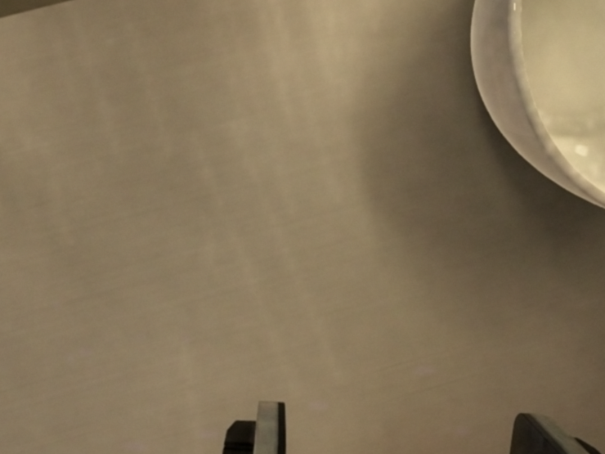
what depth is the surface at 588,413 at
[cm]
Approximately 30.8 centimetres.

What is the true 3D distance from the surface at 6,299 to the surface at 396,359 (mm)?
They're about 166 millimetres apart.

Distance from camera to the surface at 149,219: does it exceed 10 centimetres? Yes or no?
yes

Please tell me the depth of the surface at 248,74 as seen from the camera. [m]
0.253 metres from the camera.

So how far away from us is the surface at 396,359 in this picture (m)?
The surface at 396,359 sits about 0.284 metres away.

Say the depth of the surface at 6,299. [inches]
Somewhere near 9.6 inches.

